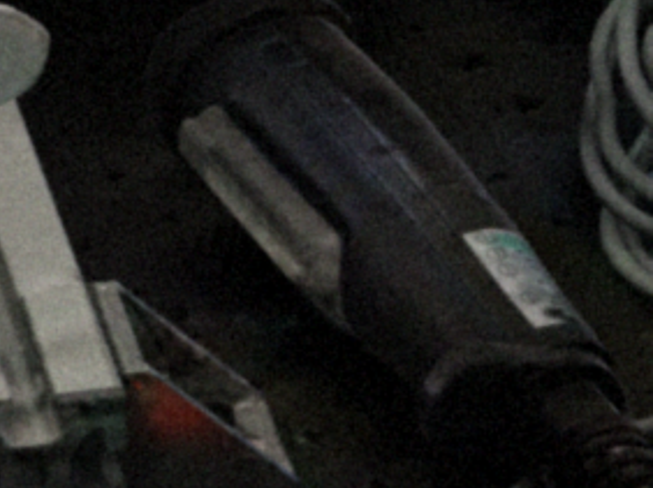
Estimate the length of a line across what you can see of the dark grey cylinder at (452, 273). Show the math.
True span ≈ 4.3 cm
Edges: (370, 348), (511, 221)
Span in pixels = √((511 - 370)² + (348 - 221)²) = 190 px
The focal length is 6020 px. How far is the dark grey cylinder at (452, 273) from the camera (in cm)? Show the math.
Depth = focal length · true span / span in pixels = 6020 · 4.3 / 190 = 136.2 cm
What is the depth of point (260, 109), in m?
1.393
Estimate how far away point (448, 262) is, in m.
1.334
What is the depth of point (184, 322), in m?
1.384
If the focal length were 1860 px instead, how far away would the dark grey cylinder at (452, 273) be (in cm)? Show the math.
Depth = focal length · true span / span in pixels = 1860 · 4.3 / 190 = 42.1 cm
